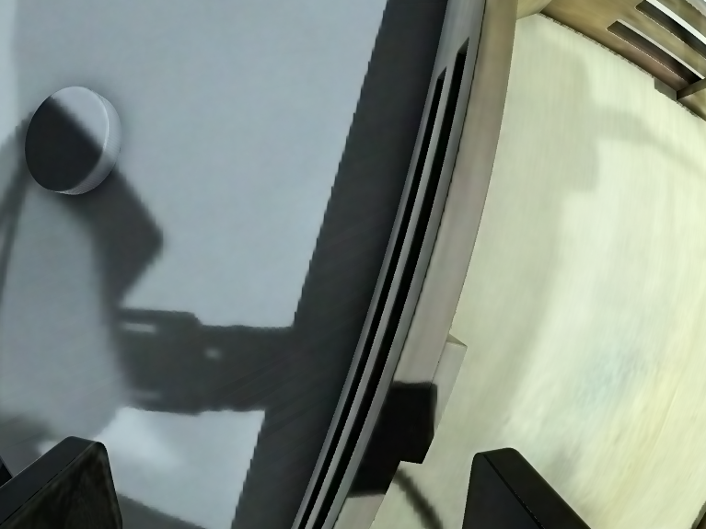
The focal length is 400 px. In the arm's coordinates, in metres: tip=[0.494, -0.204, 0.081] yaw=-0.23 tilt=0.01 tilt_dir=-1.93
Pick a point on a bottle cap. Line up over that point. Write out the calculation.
Bottle cap: at (67, 120)
Where the gripper would land: (303, 368)
Gap right in the image ≈ -0.087 m
Gap up in the image ≈ 0.087 m
Image right, in the arm's axes = (cos(yaw), sin(yaw)) = (cos(-0.23), sin(-0.23)) = (0.974, -0.228)
Image up, in the arm's axes = (-sin(yaw), cos(yaw)) = (0.228, 0.974)
Move = gap right * image right + gap up * image up = -0.087 * (0.974, -0.228) + 0.087 * (0.228, 0.974) = (-0.065, 0.105) m
Goal = tip + move = (0.494, -0.204) + (-0.065, 0.105) = (0.429, -0.099) m
Length of the move = sqrt((-0.065)^2 + 0.105^2) = 0.123 m
Already lined up (within 0.02 m)? 0.123 >= 0.02, so no
